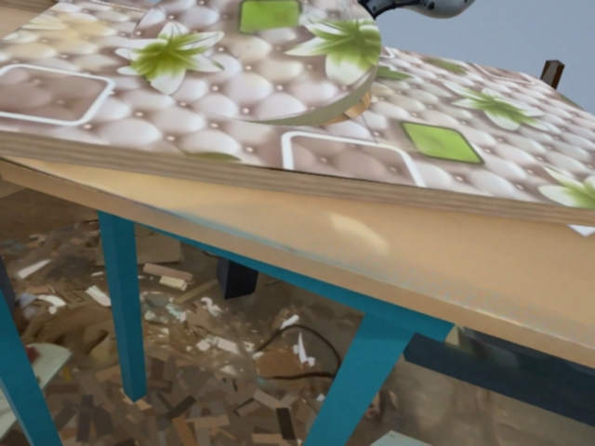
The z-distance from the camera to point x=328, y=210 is 11.7 inches.
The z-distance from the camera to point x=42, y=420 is 28.7 inches.
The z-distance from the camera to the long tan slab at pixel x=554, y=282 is 11.3 inches.
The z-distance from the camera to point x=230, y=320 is 54.9 inches.
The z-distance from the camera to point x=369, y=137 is 14.1 inches.
